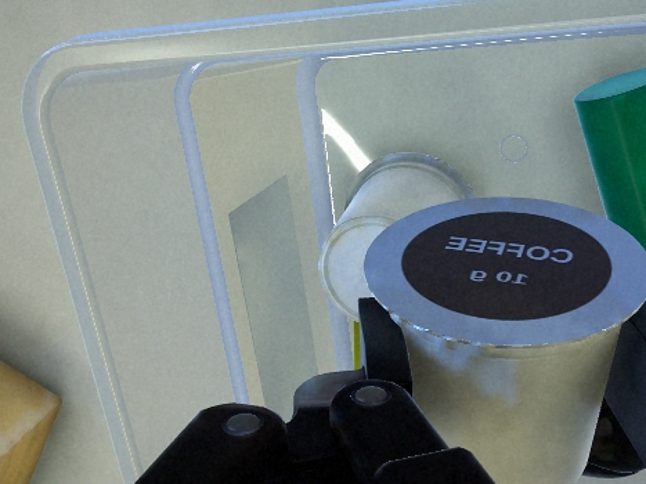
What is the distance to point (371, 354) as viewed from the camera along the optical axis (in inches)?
5.53

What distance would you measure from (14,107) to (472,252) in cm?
23.5

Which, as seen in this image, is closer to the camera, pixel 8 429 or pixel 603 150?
pixel 603 150

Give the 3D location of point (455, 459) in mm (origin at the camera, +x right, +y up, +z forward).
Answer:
(16, -26, 100)

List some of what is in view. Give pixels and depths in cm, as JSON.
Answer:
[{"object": "green cylinder", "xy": [637, 107], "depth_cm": 23.1}]

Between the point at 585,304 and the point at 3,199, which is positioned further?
the point at 3,199

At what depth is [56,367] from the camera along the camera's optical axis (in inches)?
15.05

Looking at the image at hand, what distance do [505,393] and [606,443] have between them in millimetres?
119

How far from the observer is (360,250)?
25.5 cm

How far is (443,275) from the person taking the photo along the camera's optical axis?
6.04 inches

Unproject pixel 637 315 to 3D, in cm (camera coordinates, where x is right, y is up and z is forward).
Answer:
(5.6, -1.3, 15.1)

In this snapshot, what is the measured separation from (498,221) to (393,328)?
0.114 ft

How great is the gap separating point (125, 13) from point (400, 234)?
17.9 centimetres

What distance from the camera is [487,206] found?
0.577 ft

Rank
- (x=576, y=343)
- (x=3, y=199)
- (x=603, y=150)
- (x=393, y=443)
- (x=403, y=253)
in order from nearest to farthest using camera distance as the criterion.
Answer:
(x=393, y=443) → (x=576, y=343) → (x=403, y=253) → (x=603, y=150) → (x=3, y=199)

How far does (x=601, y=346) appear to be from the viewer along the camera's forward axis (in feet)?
0.473

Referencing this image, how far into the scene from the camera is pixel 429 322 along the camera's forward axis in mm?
141

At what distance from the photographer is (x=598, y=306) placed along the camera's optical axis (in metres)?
0.141
